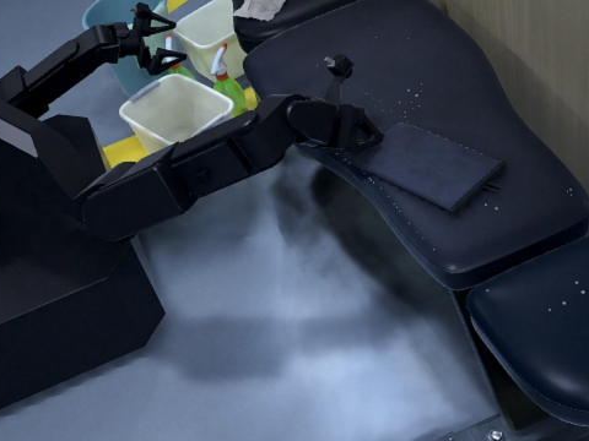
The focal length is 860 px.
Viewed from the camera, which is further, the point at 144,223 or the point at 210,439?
the point at 210,439

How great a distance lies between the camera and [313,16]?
1.70 meters

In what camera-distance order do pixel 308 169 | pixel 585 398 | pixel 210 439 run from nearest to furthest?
1. pixel 585 398
2. pixel 210 439
3. pixel 308 169

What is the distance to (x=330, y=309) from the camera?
1726 millimetres

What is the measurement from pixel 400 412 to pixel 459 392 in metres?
0.11

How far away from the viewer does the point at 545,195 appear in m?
1.20

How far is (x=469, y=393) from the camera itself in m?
1.52

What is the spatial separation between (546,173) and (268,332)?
2.289ft

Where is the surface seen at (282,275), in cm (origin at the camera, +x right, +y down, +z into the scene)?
(-2.5, 11.5, 182.1)

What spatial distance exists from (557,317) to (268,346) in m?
0.75

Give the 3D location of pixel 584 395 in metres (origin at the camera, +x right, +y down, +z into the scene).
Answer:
(0.324, 0.195, 0.980)

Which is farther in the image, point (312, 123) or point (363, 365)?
point (363, 365)

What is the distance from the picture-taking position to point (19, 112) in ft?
4.39

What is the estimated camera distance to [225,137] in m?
1.20

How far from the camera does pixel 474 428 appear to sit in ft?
4.61

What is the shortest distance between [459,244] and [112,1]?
1575 millimetres

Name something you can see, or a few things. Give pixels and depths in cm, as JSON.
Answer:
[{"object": "dark grey cloth", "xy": [422, 153], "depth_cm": 129.0}]

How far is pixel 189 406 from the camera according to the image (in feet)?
5.34
